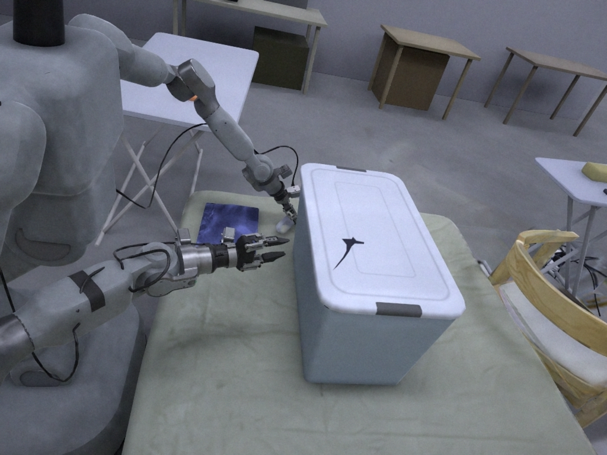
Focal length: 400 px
Okay, the surface at (29, 46) versus the storage box lid at (390, 258): which one's closer to the camera?
[a] the surface at (29, 46) [b] the storage box lid at (390, 258)
Answer: [a]
Is the surface at (57, 226) out past 30 cm from the camera?
[a] No [b] Yes
Answer: [b]
distance from camera to the surface at (222, 281)?
[a] 128.5 cm [b] 83.1 cm
Answer: [a]
What is the depth value of the surface at (318, 179)?
[a] 232.9 cm [b] 446.5 cm [c] 121.5 cm
Answer: [c]
Looking at this photo, is the surface at (47, 400) or the surface at (246, 442) farther from where the picture was taken?
[a] the surface at (246, 442) [b] the surface at (47, 400)
Answer: [b]
What's the depth to the surface at (510, 439)?
[a] 23.2 cm [b] 10.9 cm [c] 104.5 cm [d] 49.2 cm
Answer: [c]
How far off is the surface at (510, 439) from the storage box lid at (390, 258)?
[a] 39.7 cm [b] 59.0 cm
Answer: [b]
